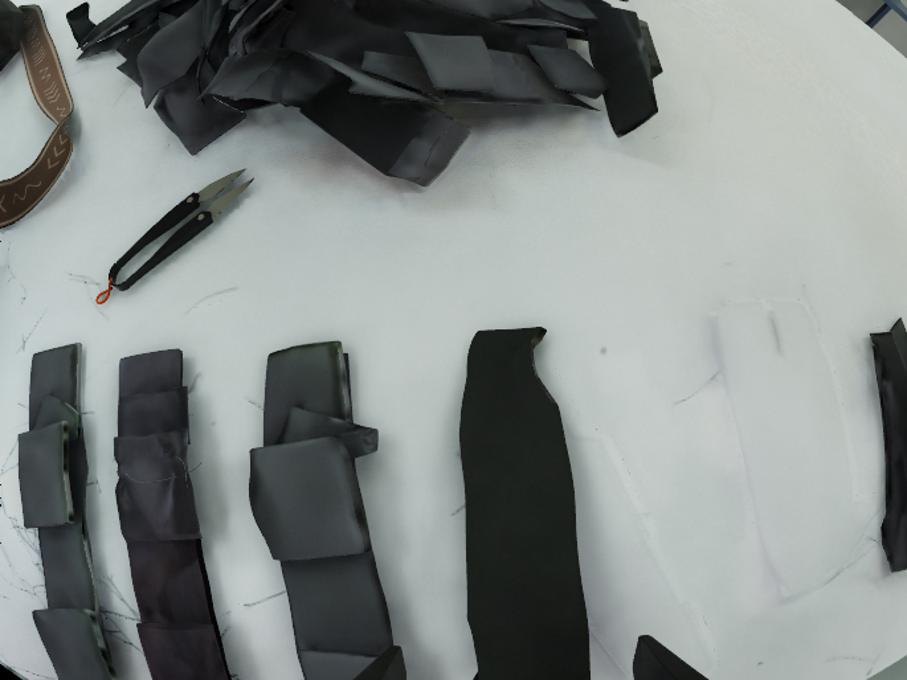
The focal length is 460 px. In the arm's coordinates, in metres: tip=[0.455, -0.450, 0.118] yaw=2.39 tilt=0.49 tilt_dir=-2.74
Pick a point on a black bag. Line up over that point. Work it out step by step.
Black bag: pixel (28, 188)
Going straight down, the gripper lands at: (477, 595)
Offset right in the picture ~ -0.329 m
Offset up in the picture ~ 0.221 m
Picture right, in the arm's axes = (cos(yaw), sin(yaw)) = (cos(2.39), sin(2.39)) = (-0.731, 0.683)
Picture up, in the arm's axes = (-sin(yaw), cos(yaw)) = (-0.683, -0.731)
Move = offset right * picture right + offset up * picture up = -0.329 * (-0.731, 0.683) + 0.221 * (-0.683, -0.731) = (0.090, -0.386) m
Target = tip + move = (0.455, -0.450) + (0.090, -0.386) = (0.545, -0.836) m
Length of the move = sqrt(0.090**2 + (-0.386)**2) = 0.396 m
Lined up already (within 0.02 m)? 0.396 >= 0.02, so no
